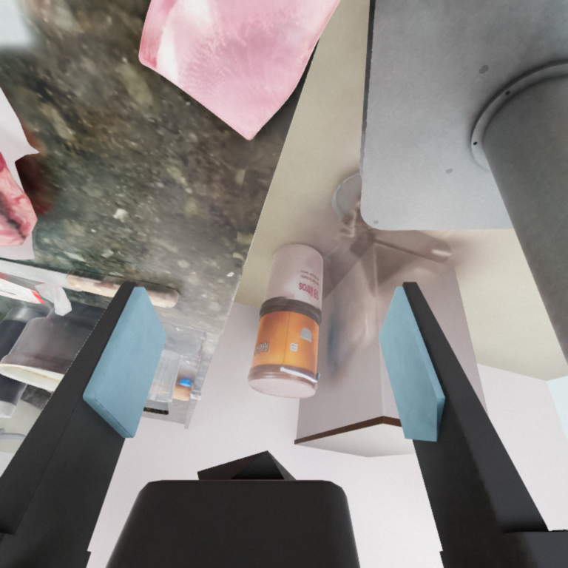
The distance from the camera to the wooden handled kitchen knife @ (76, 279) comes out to 0.388 m.
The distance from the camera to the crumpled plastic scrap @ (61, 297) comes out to 0.428 m.
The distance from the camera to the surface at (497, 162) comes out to 0.506 m.
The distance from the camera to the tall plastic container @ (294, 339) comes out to 1.249 m.
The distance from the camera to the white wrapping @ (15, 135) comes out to 0.223 m.
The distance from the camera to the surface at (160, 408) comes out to 1.479 m.
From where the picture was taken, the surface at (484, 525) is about 0.061 m away.
